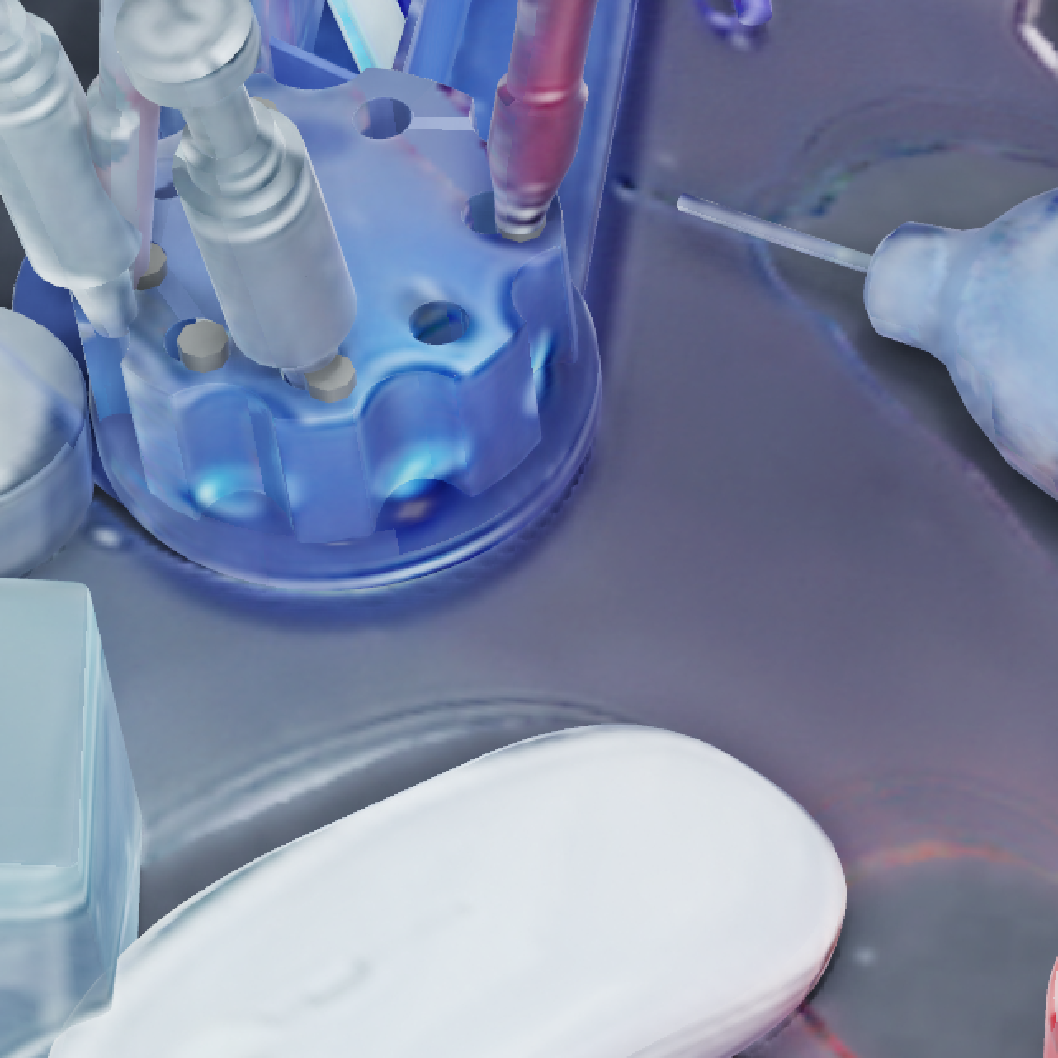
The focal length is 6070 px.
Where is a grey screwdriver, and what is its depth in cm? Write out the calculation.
Position in the image: (253, 208)
Edges: (184, 212), (311, 161)
Span in the image = sqrt((311 - 184)**2 + (212 - 161)**2) = 137 px
Actual span ~ 1.8 cm
Depth = focal length * actual span / span in the image = 6070 * 1.8 / 137 = 79.8 cm
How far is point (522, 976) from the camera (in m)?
0.780
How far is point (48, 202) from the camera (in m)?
0.814
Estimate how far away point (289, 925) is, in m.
0.788
